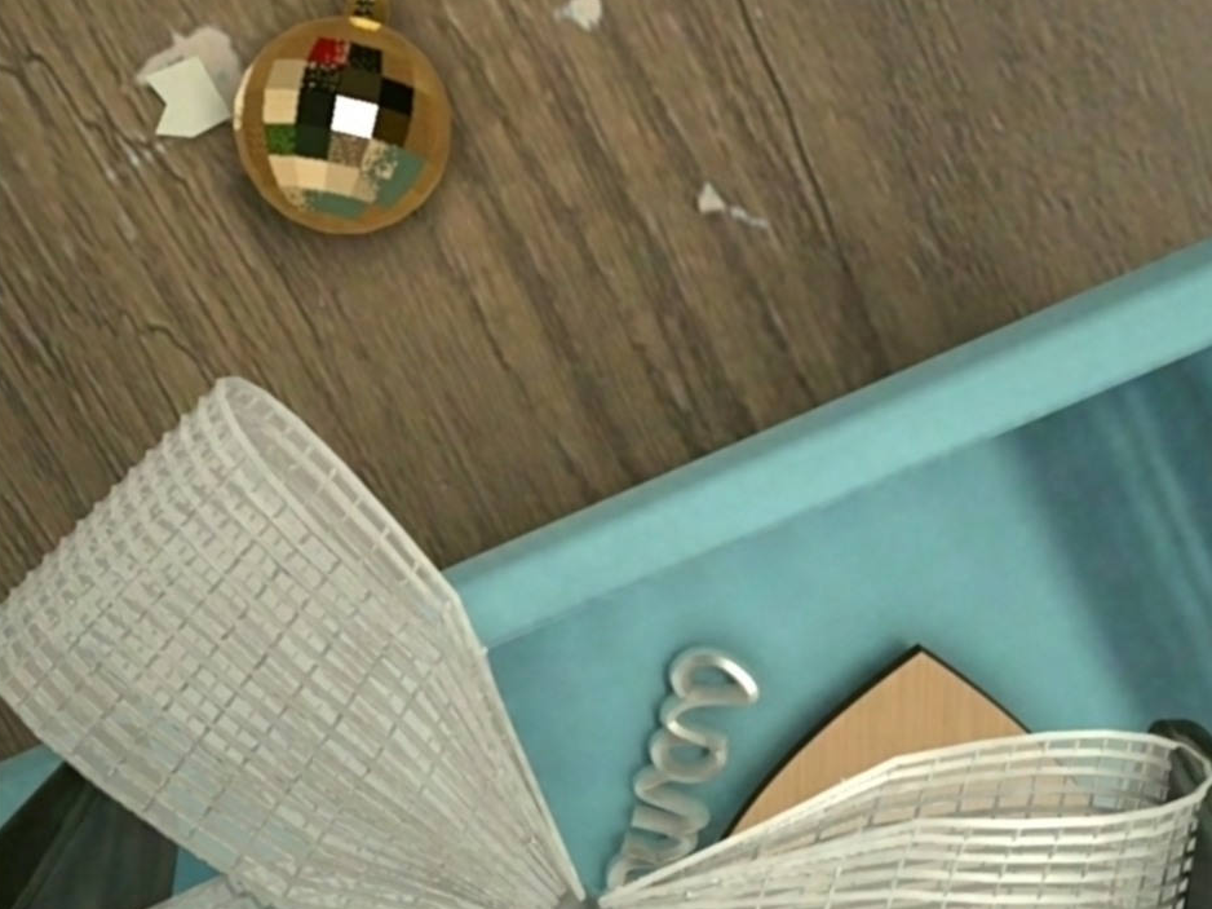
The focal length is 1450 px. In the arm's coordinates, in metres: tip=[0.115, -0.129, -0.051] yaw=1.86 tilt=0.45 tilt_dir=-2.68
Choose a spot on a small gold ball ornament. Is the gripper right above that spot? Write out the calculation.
Small gold ball ornament: pixel (321, 111)
Spot straight below the gripper: (683, 564)
Error right in the picture ≈ -0.051 m
Error up in the picture ≈ 0.041 m
Picture right, in the arm's axes = (cos(yaw), sin(yaw)) = (cos(1.86), sin(1.86)) = (-0.285, 0.958)
Picture up, in the arm's axes = (-sin(yaw), cos(yaw)) = (-0.958, -0.285)
Move = error right × picture right + error up × picture up = -0.051 × (-0.285, 0.958) + 0.041 × (-0.958, -0.285) = (-0.025, -0.061) m
New position = tip + move = (0.115, -0.129) + (-0.025, -0.061) = (0.090, -0.190) m
Distance to move = √((-0.025)² + (-0.061)²) = 0.066 m
Lined up (within 0.02 m)? 0.066 ≥ 0.02, so no
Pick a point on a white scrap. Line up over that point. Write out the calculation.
White scrap: pixel (189, 95)
Spot straight below the gripper: (683, 564)
Error right in the picture ≈ -0.079 m
Error up in the picture ≈ 0.041 m
Picture right, in the arm's axes = (cos(yaw), sin(yaw)) = (cos(1.86), sin(1.86)) = (-0.285, 0.958)
Picture up, in the arm's axes = (-sin(yaw), cos(yaw)) = (-0.958, -0.285)
Move = error right × picture right + error up × picture up = -0.079 × (-0.285, 0.958) + 0.041 × (-0.958, -0.285) = (-0.017, -0.087) m
New position = tip + move = (0.115, -0.129) + (-0.017, -0.087) = (0.098, -0.216) m
Distance to move = √((-0.017)² + (-0.087)²) = 0.089 m
Lined up before the move (within 0.02 m)? 0.089 ≥ 0.02, so no
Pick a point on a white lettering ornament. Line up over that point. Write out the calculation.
White lettering ornament: pixel (633, 850)
Spot straight below the gripper: (683, 564)
Error right in the picture ≈ -0.013 m
Error up in the picture ≈ -0.081 m
Picture right, in the arm's axes = (cos(yaw), sin(yaw)) = (cos(1.86), sin(1.86)) = (-0.285, 0.958)
Picture up, in the arm's axes = (-sin(yaw), cos(yaw)) = (-0.958, -0.285)
Move = error right × picture right + error up × picture up = -0.013 × (-0.285, 0.958) + (-0.081) × (-0.958, -0.285) = (0.081, 0.011) m
New position = tip + move = (0.115, -0.129) + (0.081, 0.011) = (0.196, -0.118) m
Distance to move = √(0.081² + 0.011²) = 0.082 m
Lined up before the move (within 0.02 m)? 0.082 ≥ 0.02, so no
